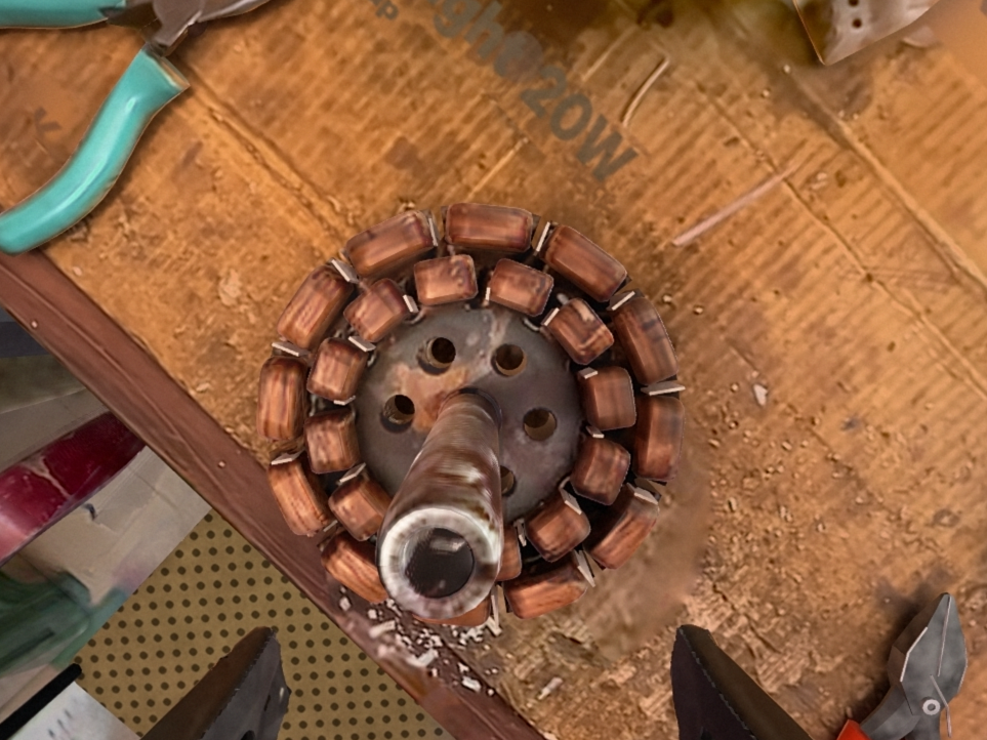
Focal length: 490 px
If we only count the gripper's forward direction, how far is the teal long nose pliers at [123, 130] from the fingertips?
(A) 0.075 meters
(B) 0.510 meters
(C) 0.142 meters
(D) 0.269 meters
C
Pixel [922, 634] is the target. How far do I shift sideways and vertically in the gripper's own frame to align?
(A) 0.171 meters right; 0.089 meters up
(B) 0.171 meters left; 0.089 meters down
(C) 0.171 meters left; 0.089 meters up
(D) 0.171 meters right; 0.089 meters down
D
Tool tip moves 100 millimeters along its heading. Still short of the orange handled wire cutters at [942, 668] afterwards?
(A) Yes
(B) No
B
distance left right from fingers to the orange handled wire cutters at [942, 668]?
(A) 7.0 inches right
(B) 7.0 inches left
A
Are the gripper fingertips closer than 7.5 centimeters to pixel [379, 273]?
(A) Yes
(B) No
B
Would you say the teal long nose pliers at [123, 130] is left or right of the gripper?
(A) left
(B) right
A
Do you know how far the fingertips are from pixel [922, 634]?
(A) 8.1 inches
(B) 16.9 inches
A
